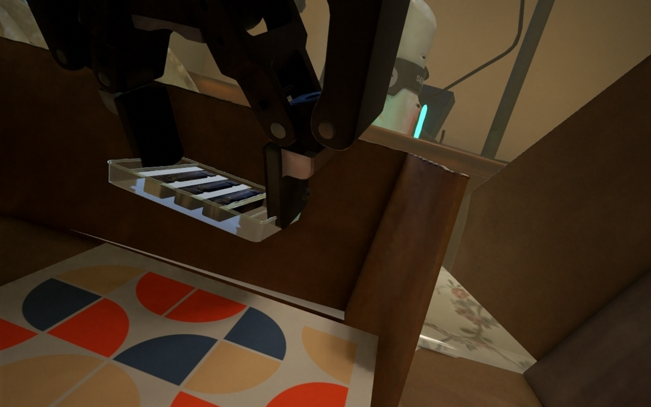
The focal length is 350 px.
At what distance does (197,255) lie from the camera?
21.4cm

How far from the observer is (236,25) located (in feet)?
0.305

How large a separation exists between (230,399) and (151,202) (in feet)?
0.517

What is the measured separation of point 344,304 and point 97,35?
0.171 meters

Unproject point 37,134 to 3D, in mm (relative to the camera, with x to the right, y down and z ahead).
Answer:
(-173, -42, 211)

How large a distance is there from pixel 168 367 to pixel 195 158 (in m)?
0.132

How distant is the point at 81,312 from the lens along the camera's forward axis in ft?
0.325

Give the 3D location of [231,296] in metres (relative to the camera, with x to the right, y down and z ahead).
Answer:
(-0.033, 0.032, 0.123)

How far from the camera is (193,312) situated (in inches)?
4.35

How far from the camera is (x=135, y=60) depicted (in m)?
0.134

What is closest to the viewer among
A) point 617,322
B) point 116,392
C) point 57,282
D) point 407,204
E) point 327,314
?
point 116,392

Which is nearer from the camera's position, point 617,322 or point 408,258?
point 408,258

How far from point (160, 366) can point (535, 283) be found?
181 mm

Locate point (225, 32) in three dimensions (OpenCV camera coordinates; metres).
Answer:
(-0.027, -0.045, 0.094)

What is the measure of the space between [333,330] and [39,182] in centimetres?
21.4

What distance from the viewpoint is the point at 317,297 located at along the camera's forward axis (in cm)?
21.0

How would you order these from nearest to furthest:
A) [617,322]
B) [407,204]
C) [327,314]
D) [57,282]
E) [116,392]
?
[116,392] → [57,282] → [407,204] → [617,322] → [327,314]

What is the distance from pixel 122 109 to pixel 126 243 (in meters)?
0.109

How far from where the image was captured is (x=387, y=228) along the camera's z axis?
0.167 metres

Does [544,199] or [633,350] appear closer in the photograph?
[633,350]

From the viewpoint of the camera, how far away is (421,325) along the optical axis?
0.096 meters

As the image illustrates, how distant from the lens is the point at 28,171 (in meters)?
0.218

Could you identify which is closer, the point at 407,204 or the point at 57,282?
the point at 57,282
